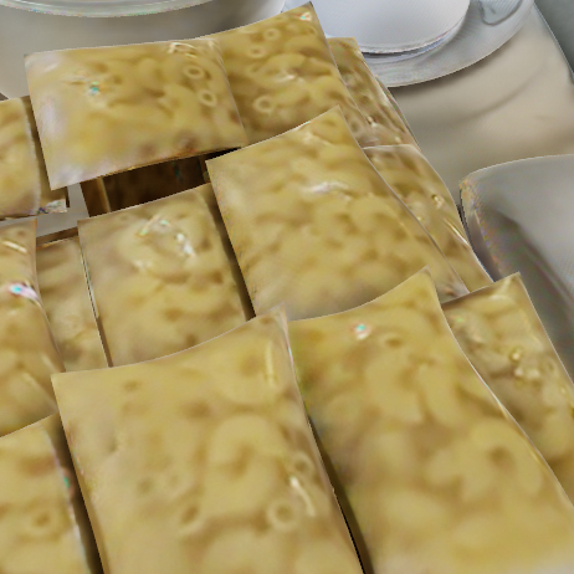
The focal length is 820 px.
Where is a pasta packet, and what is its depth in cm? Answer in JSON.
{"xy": [165, 97], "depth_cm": 24.9}
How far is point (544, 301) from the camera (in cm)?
33.3
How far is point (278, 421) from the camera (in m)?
0.172
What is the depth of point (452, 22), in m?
0.420
